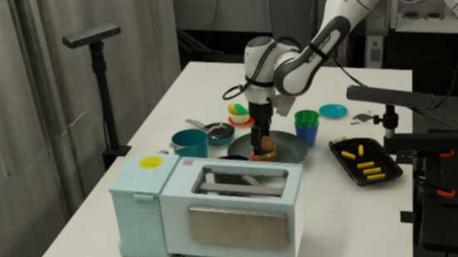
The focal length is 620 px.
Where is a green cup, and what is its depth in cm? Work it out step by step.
Position in the image: (304, 117)
Edge pixels: (294, 118), (318, 118)
Span in pixels = 318 − 294 = 24 px
Real span ≈ 7.5 cm
Distance from the camera = focal length × real span ÷ span in pixels = 620 × 7.5 ÷ 24 = 193.8 cm
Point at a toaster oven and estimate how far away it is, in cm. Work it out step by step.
Position in the image: (150, 214)
Edge pixels: (112, 201), (304, 218)
Span in pixels = √((304 − 112)² + (218 − 201)²) = 193 px
Real span ≈ 46.0 cm
Distance from the camera = focal length × real span ÷ span in pixels = 620 × 46.0 ÷ 193 = 147.8 cm
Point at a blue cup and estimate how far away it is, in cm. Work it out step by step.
Position in the image: (312, 133)
Edge pixels: (296, 134), (317, 133)
Span in pixels = √((317 − 296)² + (134 − 133)²) = 21 px
Real span ≈ 6.5 cm
Distance from the camera = focal length × real span ÷ span in pixels = 620 × 6.5 ÷ 21 = 191.9 cm
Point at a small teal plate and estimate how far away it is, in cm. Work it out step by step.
Position in the image: (326, 108)
Edge pixels: (318, 110), (347, 110)
Span in pixels = 347 − 318 = 29 px
Real span ≈ 9.8 cm
Distance from the camera = focal length × real span ÷ span in pixels = 620 × 9.8 ÷ 29 = 209.5 cm
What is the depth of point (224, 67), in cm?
258.3
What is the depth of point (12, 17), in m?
2.16
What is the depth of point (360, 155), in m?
1.93
